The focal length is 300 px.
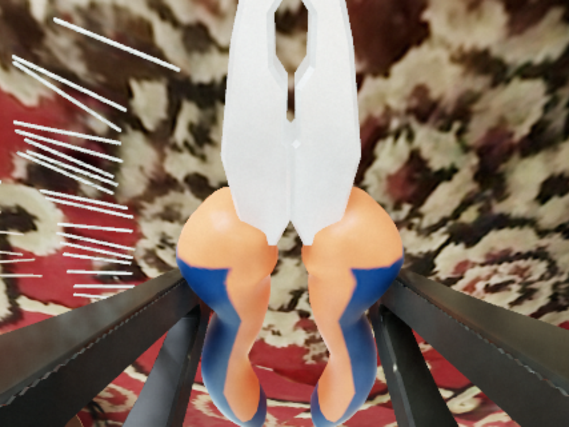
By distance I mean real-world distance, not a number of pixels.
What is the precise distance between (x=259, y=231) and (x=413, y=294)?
3.2cm

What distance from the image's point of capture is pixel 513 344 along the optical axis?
36 millimetres

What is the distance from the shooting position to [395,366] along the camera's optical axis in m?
0.070

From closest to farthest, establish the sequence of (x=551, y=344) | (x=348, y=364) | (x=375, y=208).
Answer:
(x=551, y=344)
(x=375, y=208)
(x=348, y=364)

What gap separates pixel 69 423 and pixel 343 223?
272mm

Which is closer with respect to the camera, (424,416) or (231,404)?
(424,416)

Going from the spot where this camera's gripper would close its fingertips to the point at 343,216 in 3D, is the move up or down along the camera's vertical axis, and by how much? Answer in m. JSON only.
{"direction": "up", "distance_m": 0.019}

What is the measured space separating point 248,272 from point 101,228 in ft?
0.372

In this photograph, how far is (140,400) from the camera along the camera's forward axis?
66mm

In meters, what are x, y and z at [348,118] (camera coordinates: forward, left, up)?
(0.047, -0.010, 0.015)

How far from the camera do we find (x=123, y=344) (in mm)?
44

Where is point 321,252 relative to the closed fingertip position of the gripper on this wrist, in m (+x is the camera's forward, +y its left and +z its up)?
(-0.028, -0.006, 0.011)

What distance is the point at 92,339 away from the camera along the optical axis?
38 mm

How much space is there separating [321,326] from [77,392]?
2.18 inches

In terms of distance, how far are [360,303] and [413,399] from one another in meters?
0.023

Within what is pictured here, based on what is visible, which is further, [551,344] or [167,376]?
[167,376]

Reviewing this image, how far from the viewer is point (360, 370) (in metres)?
0.089

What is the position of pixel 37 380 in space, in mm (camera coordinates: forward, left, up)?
(30, 24, -16)

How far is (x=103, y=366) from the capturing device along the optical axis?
0.040 metres

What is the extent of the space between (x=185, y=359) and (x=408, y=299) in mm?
53

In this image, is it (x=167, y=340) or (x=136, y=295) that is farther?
(x=167, y=340)

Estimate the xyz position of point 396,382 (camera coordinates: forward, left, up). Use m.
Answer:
(0.069, -0.026, -0.038)

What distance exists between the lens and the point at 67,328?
4.1 centimetres

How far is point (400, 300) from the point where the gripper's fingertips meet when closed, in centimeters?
3.5

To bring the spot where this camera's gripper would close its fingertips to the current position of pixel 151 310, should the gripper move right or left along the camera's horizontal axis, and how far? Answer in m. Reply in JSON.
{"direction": "left", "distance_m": 0.024}

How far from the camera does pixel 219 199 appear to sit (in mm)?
62

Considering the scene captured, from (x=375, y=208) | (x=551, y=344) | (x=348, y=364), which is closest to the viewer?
(x=551, y=344)
